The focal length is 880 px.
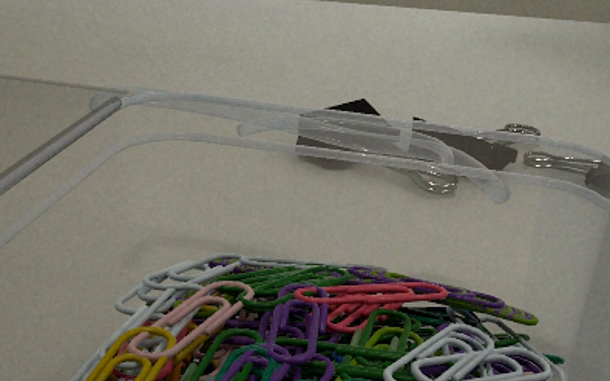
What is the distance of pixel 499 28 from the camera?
0.442 metres

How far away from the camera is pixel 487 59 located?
1.263 feet

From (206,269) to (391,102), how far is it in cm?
17.0

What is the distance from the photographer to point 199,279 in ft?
0.499

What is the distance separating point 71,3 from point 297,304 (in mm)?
328

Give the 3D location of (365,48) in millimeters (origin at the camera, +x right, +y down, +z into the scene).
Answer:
(27, -62, 389)

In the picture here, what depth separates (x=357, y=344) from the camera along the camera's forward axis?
0.134m

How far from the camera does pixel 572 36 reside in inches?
17.18

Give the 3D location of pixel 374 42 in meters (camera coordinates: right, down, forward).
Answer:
(0.032, -0.067, 0.401)

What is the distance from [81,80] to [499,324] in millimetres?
206

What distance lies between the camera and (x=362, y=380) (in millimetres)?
121

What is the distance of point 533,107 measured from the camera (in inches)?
12.80

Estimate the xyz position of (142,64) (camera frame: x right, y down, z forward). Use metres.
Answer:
(-0.061, -0.048, 0.348)

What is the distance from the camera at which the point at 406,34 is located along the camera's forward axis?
0.418 m

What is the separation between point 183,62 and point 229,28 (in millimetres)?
61

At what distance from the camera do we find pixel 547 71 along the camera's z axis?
1.221ft
